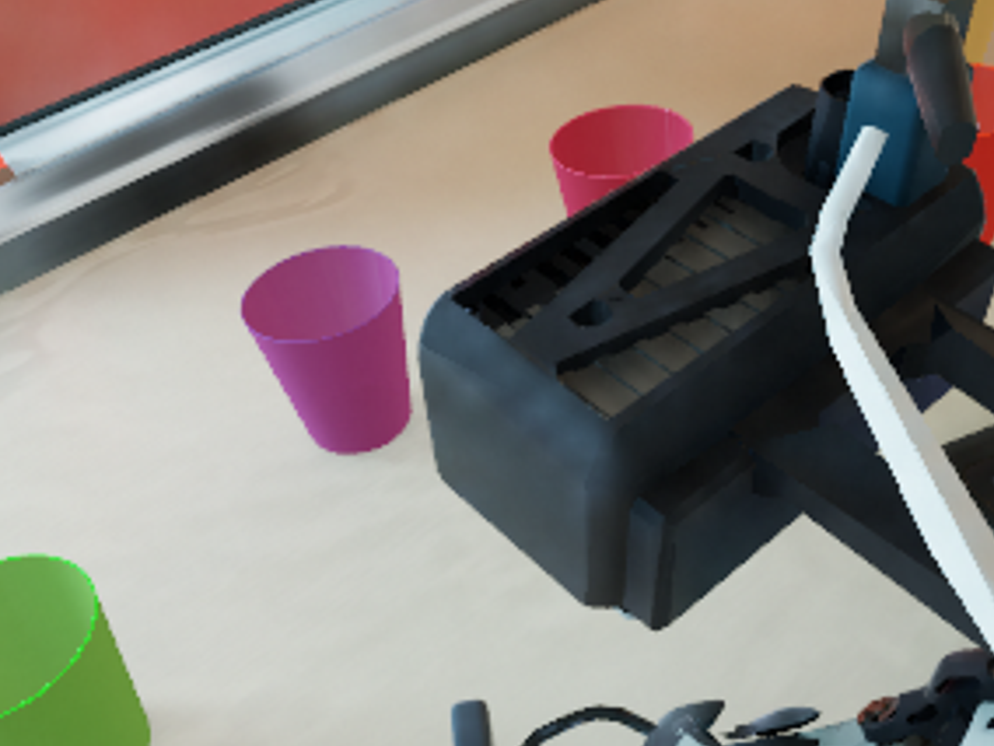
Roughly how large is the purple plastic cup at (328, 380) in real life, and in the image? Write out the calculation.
Actual span ~ 10.6 cm
Opposite edges: (316, 248), (336, 454)
Span in pixels = sqrt((336 - 316)**2 + (454 - 248)**2) = 207 px
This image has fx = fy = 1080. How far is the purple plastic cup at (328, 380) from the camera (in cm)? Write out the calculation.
Distance = focal length * actual span / span in pixels = 1080 * 10.6 / 207 = 55.3 cm
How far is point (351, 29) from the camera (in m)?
0.84
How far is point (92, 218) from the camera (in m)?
0.76
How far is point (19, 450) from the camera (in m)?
0.61
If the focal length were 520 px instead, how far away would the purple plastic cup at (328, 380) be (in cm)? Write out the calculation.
Distance = focal length * actual span / span in pixels = 520 * 10.6 / 207 = 26.6 cm
